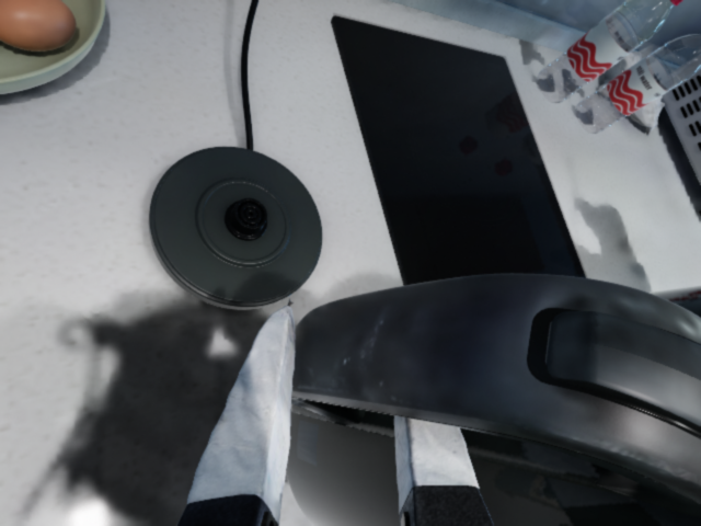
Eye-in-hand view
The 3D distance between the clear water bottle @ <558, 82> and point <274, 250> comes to 56.9 centimeters.
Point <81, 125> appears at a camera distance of 30.4 centimeters.
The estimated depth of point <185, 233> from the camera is 30.0 centimeters.
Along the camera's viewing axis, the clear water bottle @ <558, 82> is 63.5 centimeters out.
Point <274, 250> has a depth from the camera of 32.9 centimeters.
